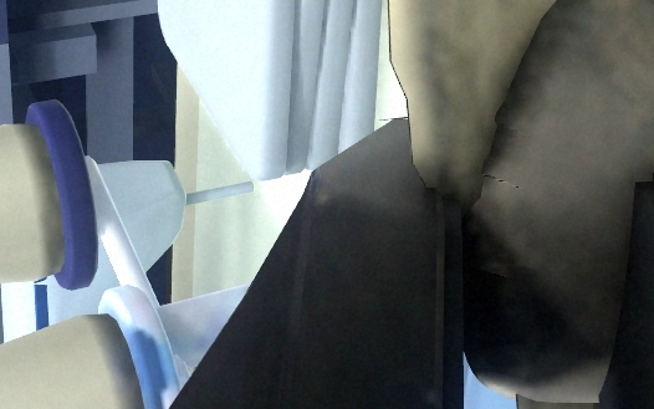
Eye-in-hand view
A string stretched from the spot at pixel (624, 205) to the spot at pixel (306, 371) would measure 27 millimetres.
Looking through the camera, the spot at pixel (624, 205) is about 85 millimetres away.
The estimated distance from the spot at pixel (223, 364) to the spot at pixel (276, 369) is 3 millimetres.
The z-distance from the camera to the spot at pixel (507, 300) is 87 millimetres.
